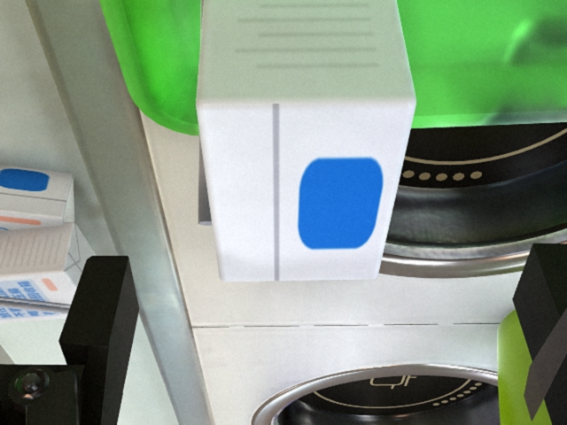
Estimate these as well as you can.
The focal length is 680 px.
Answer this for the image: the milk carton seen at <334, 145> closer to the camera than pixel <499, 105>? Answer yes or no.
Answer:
yes
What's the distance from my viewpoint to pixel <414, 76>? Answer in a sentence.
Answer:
From where the picture was taken, pixel <414, 76> is about 24.6 cm away.
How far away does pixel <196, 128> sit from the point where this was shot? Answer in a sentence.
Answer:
Pixel <196, 128> sits 25.1 cm from the camera.
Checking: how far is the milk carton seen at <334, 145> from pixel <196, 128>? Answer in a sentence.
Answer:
A straight line from the milk carton seen at <334, 145> to pixel <196, 128> would be 13.0 cm long.
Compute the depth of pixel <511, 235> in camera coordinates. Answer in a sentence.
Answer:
Pixel <511, 235> appears at a camera distance of 35.6 cm.
